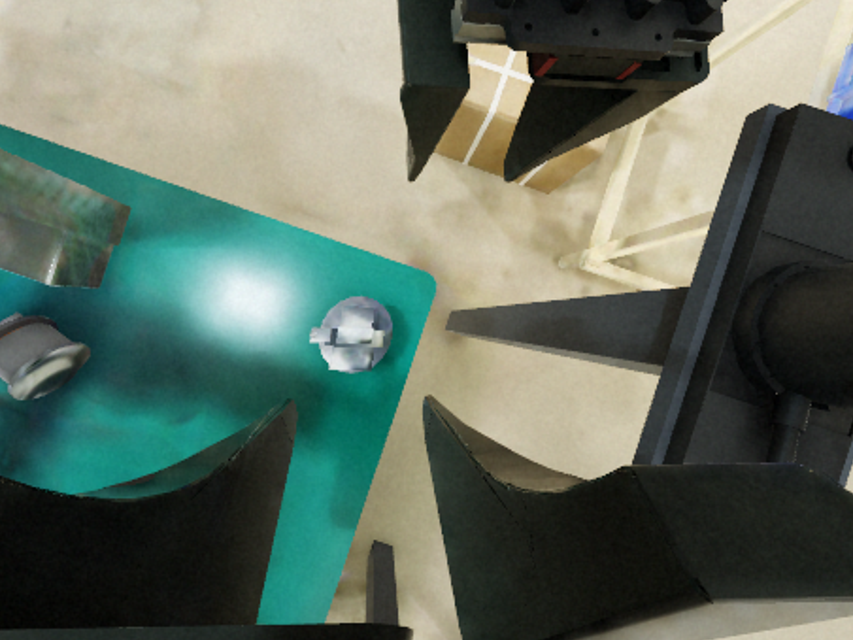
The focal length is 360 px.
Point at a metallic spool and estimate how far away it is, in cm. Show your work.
Pixel: (353, 327)
Opposite edges: (328, 363), (383, 307)
Size in the image = √((383 − 328)² + (363 − 307)²) = 78 px
Real size ≈ 3.5 cm
Depth = focal length × real size ÷ size in the image = 360 × 3.5 ÷ 78 = 16.2 cm
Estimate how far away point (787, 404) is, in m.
0.161
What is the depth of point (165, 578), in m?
0.061
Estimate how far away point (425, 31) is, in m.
0.110
